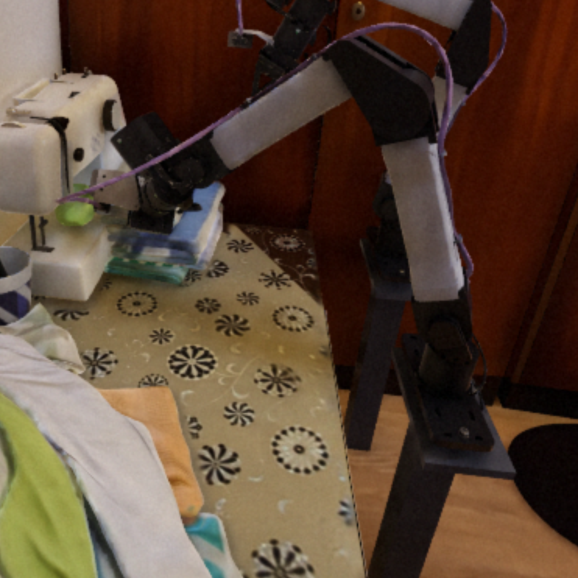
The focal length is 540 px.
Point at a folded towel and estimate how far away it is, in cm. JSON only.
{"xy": [189, 257], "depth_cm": 91.4}
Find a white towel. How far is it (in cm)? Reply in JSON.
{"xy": [155, 566], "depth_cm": 39.9}
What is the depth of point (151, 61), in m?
1.081
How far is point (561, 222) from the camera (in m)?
1.134
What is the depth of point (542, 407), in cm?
135.6
